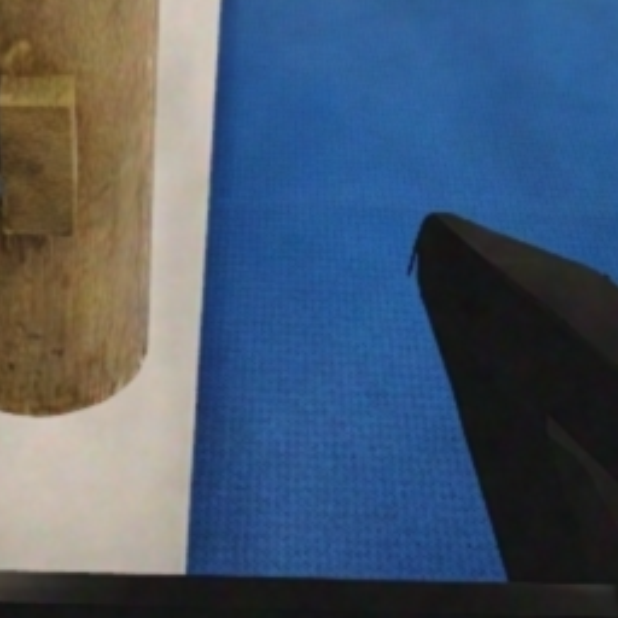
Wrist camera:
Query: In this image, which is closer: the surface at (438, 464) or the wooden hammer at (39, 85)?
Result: Between the surface at (438, 464) and the wooden hammer at (39, 85), the one that comes first in depth is the wooden hammer at (39, 85).
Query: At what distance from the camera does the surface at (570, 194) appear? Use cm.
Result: The surface at (570, 194) appears at a camera distance of 39.0 centimetres.
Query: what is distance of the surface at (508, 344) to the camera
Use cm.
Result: From the lens, the surface at (508, 344) is about 13.5 centimetres away.
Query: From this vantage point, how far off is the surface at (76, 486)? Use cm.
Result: The depth of the surface at (76, 486) is 26.9 centimetres.
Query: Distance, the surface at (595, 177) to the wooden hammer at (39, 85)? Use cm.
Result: The Euclidean distance from the surface at (595, 177) to the wooden hammer at (39, 85) measures 26.3 centimetres.
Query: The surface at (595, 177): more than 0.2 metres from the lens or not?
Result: Yep
